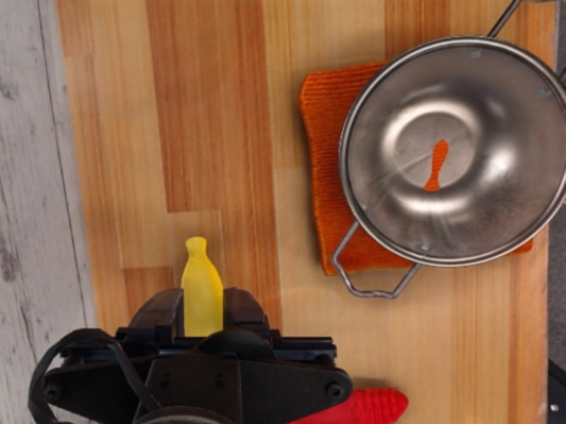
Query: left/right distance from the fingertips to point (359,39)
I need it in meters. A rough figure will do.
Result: right: 0.08 m
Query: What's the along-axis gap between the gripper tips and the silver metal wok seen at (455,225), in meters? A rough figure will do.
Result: ~0.01 m
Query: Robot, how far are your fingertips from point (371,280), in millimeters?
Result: ~96 mm
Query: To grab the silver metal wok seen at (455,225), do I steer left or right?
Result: right
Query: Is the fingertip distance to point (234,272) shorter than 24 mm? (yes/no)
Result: no
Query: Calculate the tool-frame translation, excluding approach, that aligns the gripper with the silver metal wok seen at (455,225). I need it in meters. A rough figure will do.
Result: right: 0.12 m, up: 0.04 m
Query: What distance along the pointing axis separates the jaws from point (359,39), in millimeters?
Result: ~36 mm
